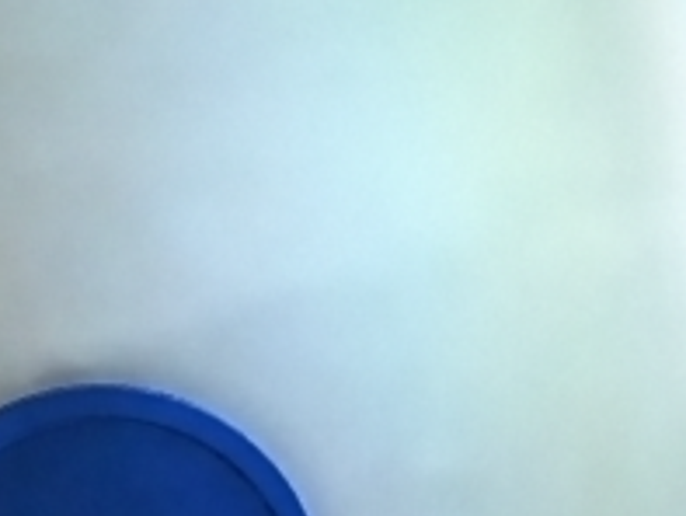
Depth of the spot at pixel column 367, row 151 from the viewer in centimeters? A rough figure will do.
Measured from the camera, the spot at pixel column 367, row 151 is 15 centimeters away.
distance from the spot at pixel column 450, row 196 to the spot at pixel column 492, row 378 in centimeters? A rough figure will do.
In the real scene, the spot at pixel column 450, row 196 and the spot at pixel column 492, row 378 are separated by 3 centimeters, point to point.
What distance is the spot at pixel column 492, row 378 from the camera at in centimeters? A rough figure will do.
Along the camera's viewing axis, the spot at pixel column 492, row 378 is 16 centimeters out.
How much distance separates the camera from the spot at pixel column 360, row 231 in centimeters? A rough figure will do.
The spot at pixel column 360, row 231 sits 15 centimeters from the camera.
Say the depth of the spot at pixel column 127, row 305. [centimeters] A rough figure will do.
The range from the camera to the spot at pixel column 127, row 305 is 14 centimeters.
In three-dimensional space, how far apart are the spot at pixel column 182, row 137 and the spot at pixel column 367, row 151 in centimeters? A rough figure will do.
In the real scene, the spot at pixel column 182, row 137 and the spot at pixel column 367, row 151 are separated by 3 centimeters, point to point.
